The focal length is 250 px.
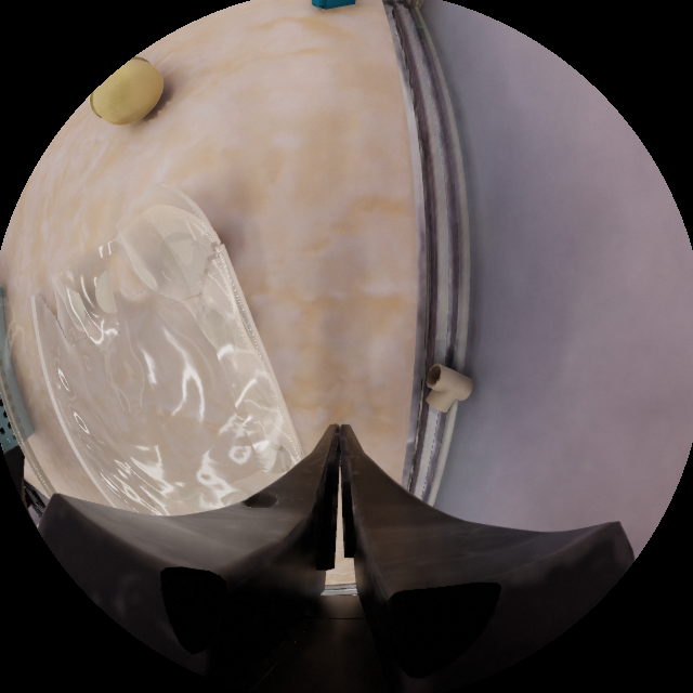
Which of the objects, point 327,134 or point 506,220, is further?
point 506,220

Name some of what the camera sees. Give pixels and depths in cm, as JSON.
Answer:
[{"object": "small beige pipe fitting", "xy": [447, 390], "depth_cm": 16.8}]

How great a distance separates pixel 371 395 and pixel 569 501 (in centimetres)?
12.6

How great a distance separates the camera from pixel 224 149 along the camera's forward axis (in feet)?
0.304

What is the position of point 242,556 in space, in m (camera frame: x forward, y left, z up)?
(0.013, 0.008, -0.016)

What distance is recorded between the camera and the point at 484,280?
15.3 cm

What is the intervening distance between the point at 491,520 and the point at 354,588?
22.5 centimetres

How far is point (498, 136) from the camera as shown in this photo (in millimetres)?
98

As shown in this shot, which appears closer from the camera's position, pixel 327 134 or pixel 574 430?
pixel 574 430

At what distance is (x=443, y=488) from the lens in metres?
0.215

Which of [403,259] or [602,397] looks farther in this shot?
[403,259]

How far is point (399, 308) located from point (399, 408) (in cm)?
5.8

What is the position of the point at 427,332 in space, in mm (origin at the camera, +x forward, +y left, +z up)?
(195, -66, 11)

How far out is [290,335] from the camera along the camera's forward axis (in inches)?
4.84

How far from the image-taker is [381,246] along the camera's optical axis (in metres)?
0.115

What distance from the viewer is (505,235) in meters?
0.123

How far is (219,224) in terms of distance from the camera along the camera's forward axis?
10.5cm

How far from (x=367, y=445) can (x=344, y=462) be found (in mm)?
80
